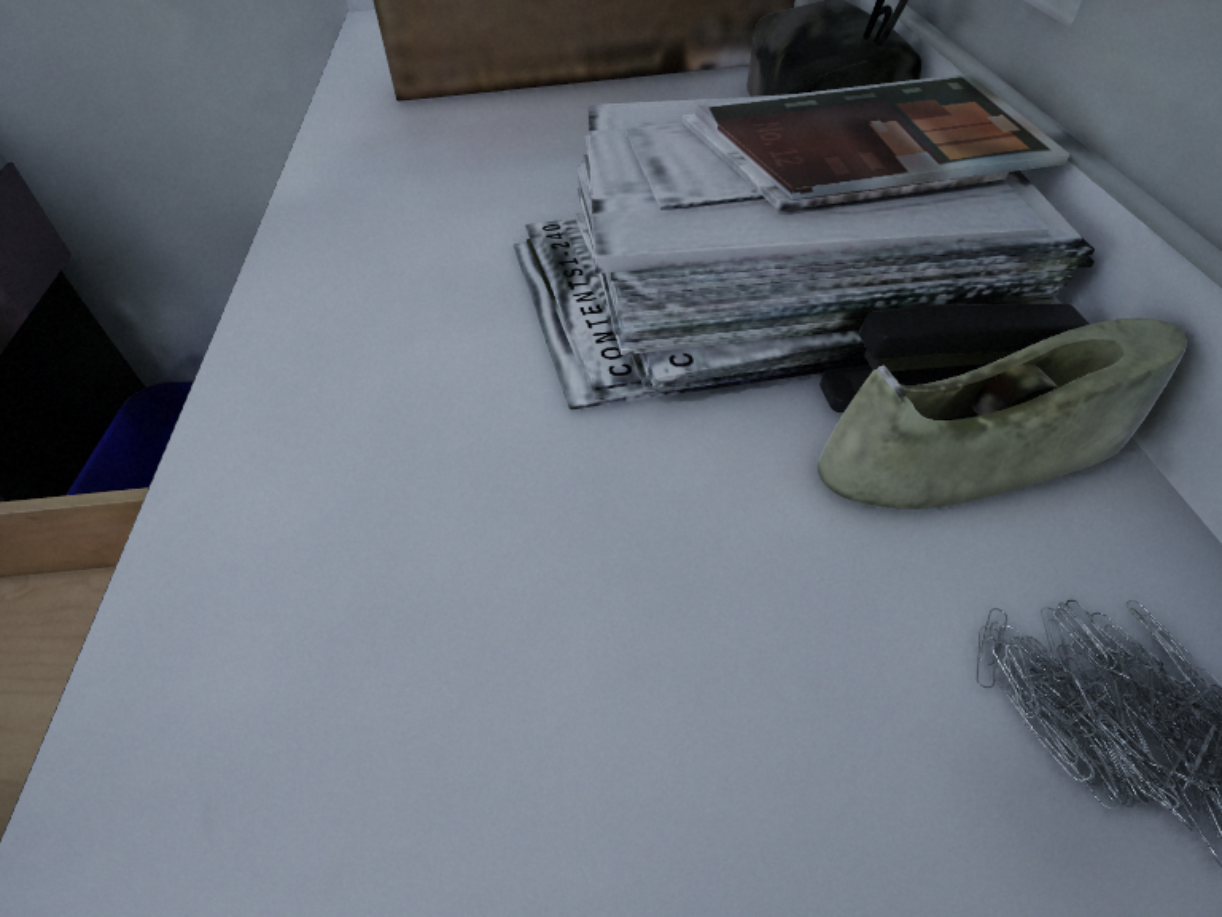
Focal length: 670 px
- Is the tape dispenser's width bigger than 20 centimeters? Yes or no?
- No
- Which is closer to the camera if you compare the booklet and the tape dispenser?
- The tape dispenser
